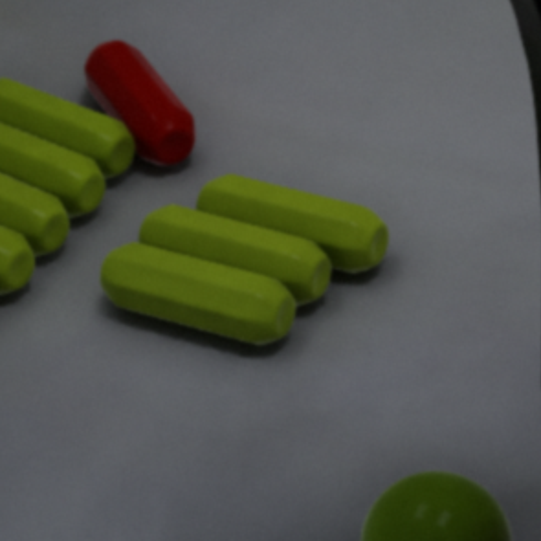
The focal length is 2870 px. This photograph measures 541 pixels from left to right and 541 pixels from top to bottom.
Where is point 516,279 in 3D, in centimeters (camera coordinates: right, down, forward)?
(6.3, 0.2, 73.7)

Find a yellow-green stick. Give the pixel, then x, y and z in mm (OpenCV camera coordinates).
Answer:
(149, 281), at (-31, 3, 729)

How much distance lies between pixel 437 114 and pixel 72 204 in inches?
4.21

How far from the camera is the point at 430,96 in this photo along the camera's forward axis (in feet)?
2.647

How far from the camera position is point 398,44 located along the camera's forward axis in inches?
32.63

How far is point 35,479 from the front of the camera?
695mm

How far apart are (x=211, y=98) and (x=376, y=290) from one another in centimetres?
10.5

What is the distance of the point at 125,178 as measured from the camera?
791 mm

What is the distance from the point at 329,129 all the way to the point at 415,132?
24 millimetres

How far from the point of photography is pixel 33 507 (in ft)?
2.256

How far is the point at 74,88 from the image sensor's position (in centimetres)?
82.9

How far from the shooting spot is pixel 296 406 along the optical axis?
2.319 feet

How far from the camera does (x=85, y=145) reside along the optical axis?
0.781 m

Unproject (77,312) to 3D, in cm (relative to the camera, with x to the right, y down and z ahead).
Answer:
(-5.0, 1.1, 74.6)

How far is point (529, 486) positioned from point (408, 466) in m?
0.030
